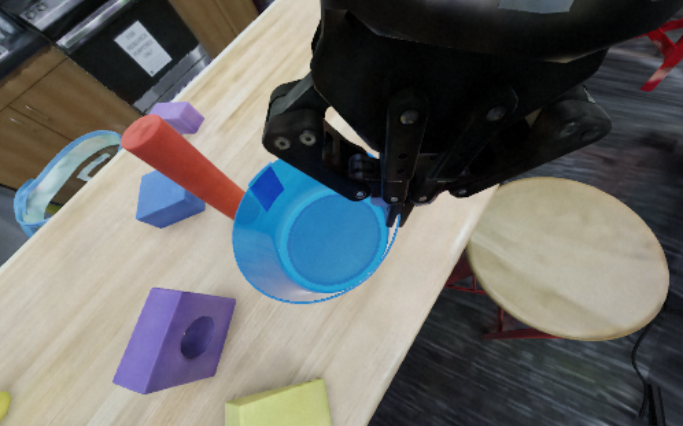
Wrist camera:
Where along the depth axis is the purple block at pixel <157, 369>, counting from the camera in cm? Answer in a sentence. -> The photo places the purple block at pixel <157, 369> at a depth of 19.2 centimeters.
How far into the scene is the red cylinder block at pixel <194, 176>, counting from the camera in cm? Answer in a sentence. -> Along the camera's viewing axis, the red cylinder block at pixel <194, 176> is 22.5 centimeters out.
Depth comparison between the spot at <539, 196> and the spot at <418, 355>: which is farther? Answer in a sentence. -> Of the spot at <539, 196> and the spot at <418, 355>, the more distant from the viewpoint is the spot at <418, 355>.
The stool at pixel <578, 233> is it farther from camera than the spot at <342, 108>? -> Yes.
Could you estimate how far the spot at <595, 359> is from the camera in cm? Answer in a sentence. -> The distance from the camera to the spot at <595, 359> is 89.8 centimeters.
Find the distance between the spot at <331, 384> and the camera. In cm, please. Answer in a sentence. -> The spot at <331, 384> lies at roughly 22.2 centimeters from the camera.
